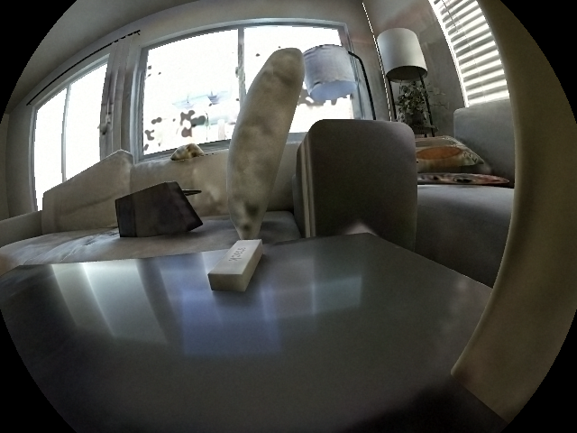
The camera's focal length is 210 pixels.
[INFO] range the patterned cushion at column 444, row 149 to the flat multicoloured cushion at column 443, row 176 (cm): 21.9
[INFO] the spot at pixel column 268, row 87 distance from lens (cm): 27.1
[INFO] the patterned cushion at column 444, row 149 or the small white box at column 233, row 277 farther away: patterned cushion
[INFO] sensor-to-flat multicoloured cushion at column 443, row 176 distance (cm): 44.2
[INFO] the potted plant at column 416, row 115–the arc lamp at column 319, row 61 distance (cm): 61.8
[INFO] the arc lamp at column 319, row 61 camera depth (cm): 94.8
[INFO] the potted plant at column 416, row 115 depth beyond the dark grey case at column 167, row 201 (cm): 51.5
